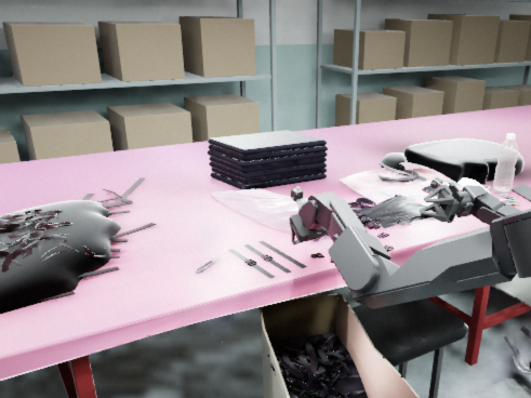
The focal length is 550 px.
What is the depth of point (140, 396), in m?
2.051
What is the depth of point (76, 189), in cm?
196.0
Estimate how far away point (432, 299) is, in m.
2.394
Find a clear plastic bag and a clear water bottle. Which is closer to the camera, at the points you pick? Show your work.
Clear plastic bag: pixel (275, 211), depth ≈ 172.0 cm
Clear water bottle: pixel (507, 169), depth ≈ 202.0 cm
Compare the depths: 172.0 < 202.0
Closer to the camera: clear plastic bag
